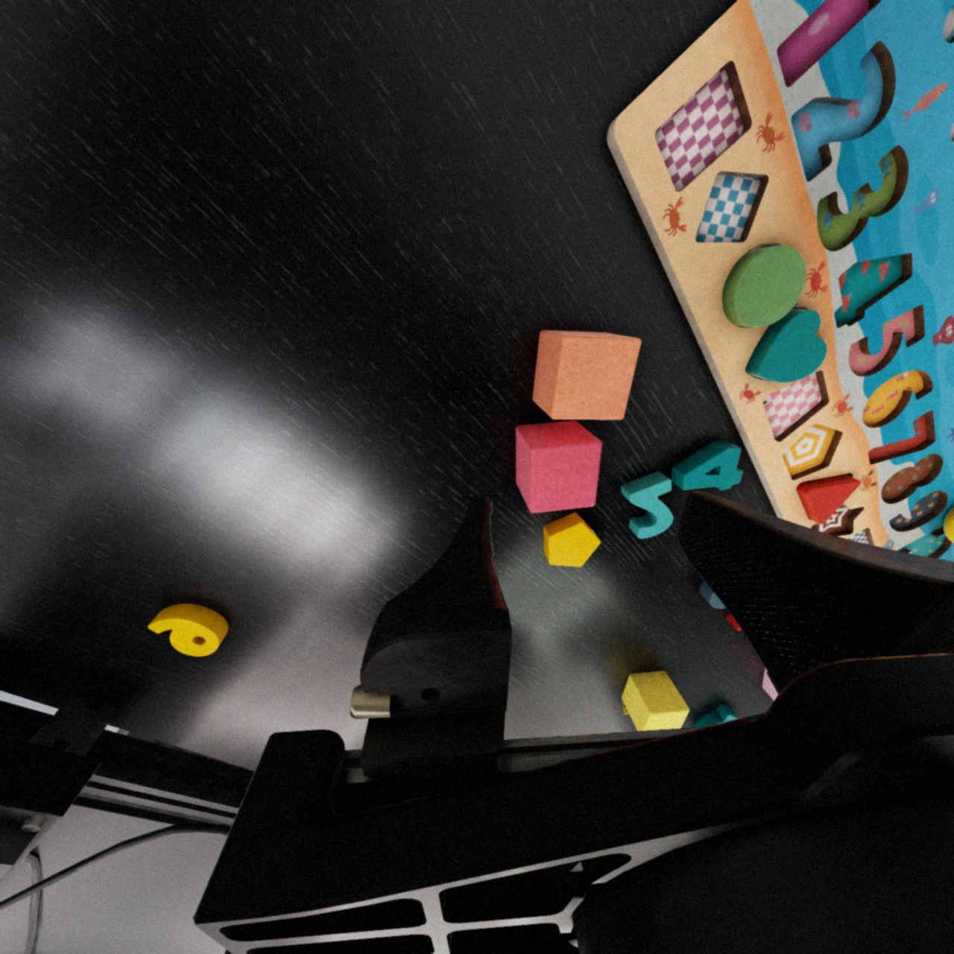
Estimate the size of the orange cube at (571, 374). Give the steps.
Real size ≈ 4.5 cm
Edges: (536, 371), (631, 381)
Apparent size = √((631 - 536)² + (381 - 371)²) = 96 px
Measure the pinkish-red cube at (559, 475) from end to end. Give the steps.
Real size ≈ 4.8 cm
Edges: (555, 421), (563, 509)
Apparent size = √((563 - 555)² + (509 - 421)²) = 88 px
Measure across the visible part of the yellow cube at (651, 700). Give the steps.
Real size ≈ 5.1 cm
Edges: (623, 703), (682, 698)
Apparent size = √((682 - 623)² + (703 - 698)²) = 59 px
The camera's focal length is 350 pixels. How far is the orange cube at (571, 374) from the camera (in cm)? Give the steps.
Depth = focal length × real size / apparent size = 350 × 4.5 / 96 = 16.4 cm
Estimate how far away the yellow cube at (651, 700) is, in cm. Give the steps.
Depth = focal length × real size / apparent size = 350 × 5.1 / 59 = 30.3 cm
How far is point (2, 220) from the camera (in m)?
0.132
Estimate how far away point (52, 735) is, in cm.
22.4
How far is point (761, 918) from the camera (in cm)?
3.0
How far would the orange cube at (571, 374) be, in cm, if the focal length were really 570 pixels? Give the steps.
Depth = focal length × real size / apparent size = 570 × 4.5 / 96 = 26.7 cm
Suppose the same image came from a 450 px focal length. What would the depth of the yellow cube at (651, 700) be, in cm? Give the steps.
Depth = focal length × real size / apparent size = 450 × 5.1 / 59 = 38.9 cm
